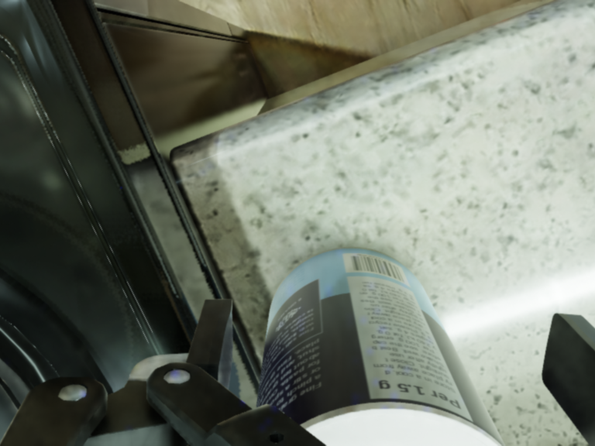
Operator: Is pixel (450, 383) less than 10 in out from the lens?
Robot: Yes
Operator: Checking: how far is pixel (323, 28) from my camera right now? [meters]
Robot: 1.076
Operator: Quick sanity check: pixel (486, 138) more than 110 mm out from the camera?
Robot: Yes
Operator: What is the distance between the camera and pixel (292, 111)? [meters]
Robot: 0.272
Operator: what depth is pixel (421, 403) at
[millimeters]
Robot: 156
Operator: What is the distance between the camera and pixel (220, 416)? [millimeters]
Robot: 98
